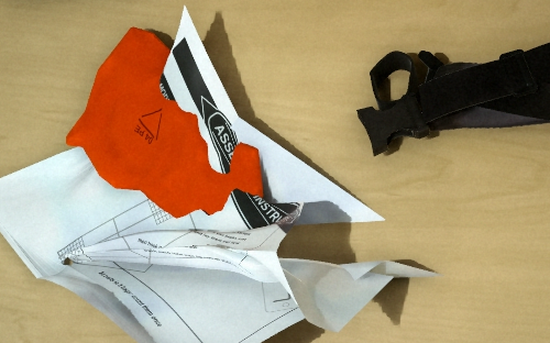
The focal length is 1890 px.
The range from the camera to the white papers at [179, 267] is 119.6 centimeters.
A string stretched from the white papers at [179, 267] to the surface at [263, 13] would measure 19.5 centimeters.
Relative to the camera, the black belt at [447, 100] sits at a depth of 119.7 centimeters.
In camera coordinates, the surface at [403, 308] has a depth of 118.1 centimeters.
